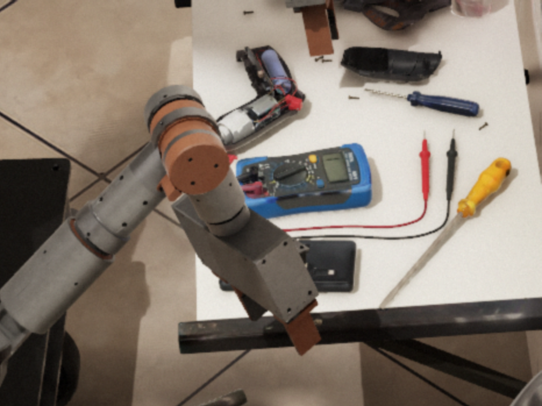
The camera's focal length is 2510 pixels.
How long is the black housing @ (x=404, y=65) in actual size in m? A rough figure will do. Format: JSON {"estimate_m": 0.1}
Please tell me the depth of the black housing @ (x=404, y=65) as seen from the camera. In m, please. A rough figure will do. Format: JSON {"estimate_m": 2.9}
